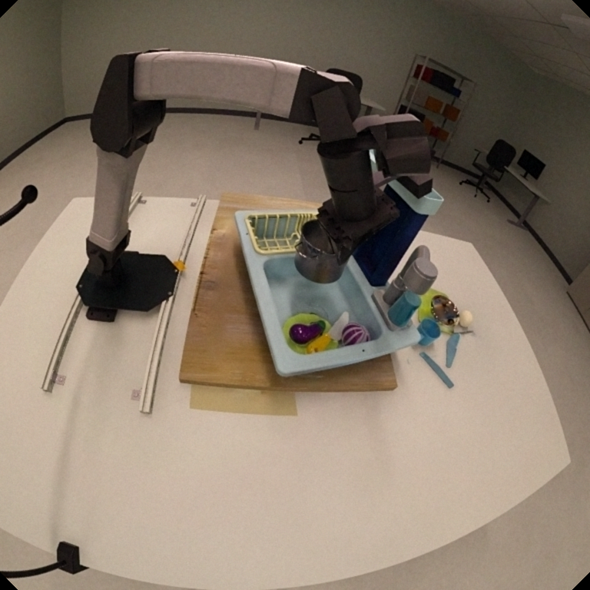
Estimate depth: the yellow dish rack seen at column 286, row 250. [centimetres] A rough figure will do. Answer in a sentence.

The estimated depth of the yellow dish rack seen at column 286, row 250 from the camera is 53 centimetres.

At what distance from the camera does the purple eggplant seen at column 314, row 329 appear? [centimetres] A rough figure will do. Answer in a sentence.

Looking through the camera, the purple eggplant seen at column 314, row 329 is about 47 centimetres away.

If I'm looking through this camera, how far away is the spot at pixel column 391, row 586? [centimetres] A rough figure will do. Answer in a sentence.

The estimated depth of the spot at pixel column 391, row 586 from the camera is 66 centimetres.

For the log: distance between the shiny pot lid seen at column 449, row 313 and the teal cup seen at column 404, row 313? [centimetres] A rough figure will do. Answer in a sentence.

The vector from the shiny pot lid seen at column 449, row 313 to the teal cup seen at column 404, row 313 has a length of 32 centimetres.

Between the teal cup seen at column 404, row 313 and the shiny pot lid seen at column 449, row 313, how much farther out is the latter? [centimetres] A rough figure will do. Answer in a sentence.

The shiny pot lid seen at column 449, row 313 is more remote from the camera than the teal cup seen at column 404, row 313 by 23 centimetres.

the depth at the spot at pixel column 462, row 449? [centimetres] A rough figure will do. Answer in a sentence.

The spot at pixel column 462, row 449 sits 43 centimetres from the camera.

